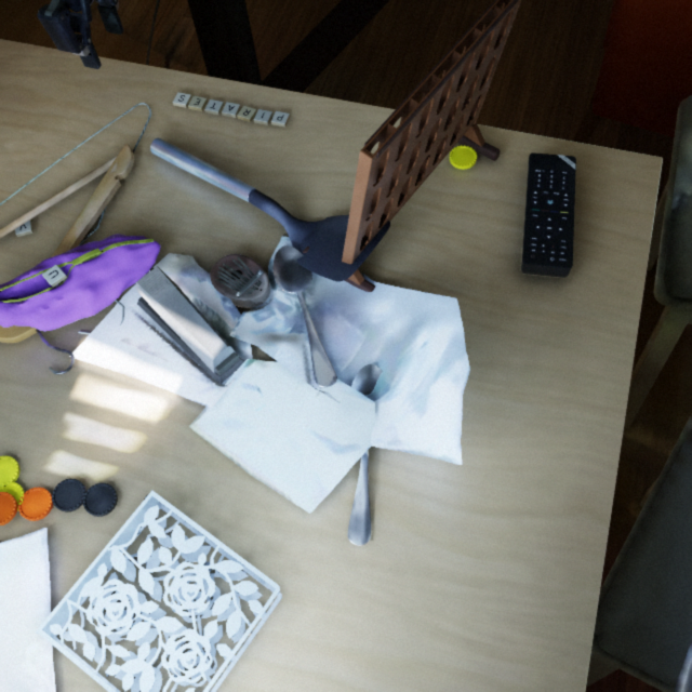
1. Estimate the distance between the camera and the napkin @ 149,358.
Around 875 mm.
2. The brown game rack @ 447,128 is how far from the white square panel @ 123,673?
approx 617 mm
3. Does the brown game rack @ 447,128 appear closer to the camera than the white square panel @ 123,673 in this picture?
Nope
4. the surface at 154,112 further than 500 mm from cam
Yep
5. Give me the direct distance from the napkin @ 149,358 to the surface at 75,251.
My estimate is 147 mm.
